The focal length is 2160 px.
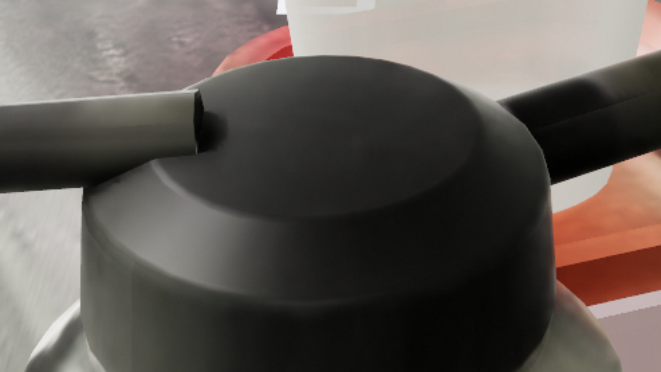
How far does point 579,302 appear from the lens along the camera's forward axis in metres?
0.42

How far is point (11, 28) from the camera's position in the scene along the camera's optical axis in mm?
770

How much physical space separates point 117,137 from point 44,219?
0.974ft

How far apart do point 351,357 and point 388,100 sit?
0.05m

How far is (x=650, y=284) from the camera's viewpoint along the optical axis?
539 mm

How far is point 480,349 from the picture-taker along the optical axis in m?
0.36

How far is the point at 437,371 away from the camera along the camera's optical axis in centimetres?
35.5

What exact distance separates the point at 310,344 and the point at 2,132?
67 millimetres

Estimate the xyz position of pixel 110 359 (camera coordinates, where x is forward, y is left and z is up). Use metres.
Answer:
(0.371, 0.037, -0.029)

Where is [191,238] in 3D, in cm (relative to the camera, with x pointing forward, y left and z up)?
(35.4, 2.3, -0.9)

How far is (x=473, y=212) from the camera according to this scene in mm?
357

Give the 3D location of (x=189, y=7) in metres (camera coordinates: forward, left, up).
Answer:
(0.782, 0.051, 0.064)

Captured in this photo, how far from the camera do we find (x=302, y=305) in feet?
1.13

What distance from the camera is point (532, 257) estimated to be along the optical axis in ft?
1.20

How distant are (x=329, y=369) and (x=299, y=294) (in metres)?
0.01

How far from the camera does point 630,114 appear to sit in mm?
397
